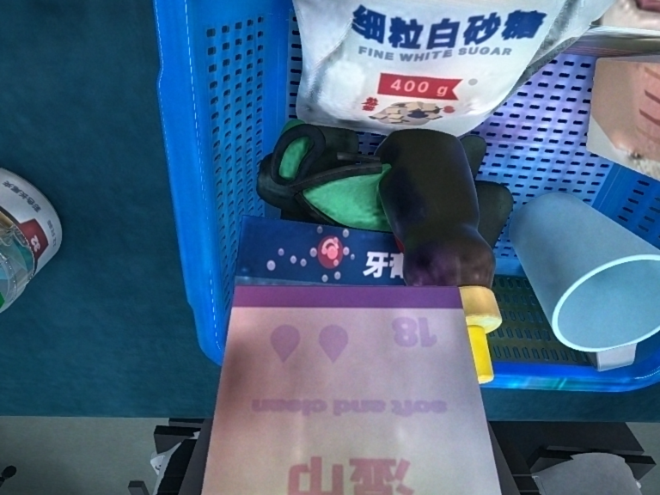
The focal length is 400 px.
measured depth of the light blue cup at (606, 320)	29 centimetres.
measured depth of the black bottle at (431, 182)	24 centimetres.
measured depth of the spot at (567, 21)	17 centimetres.
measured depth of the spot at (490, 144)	30 centimetres.
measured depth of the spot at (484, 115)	24 centimetres.
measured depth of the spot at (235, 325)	11 centimetres.
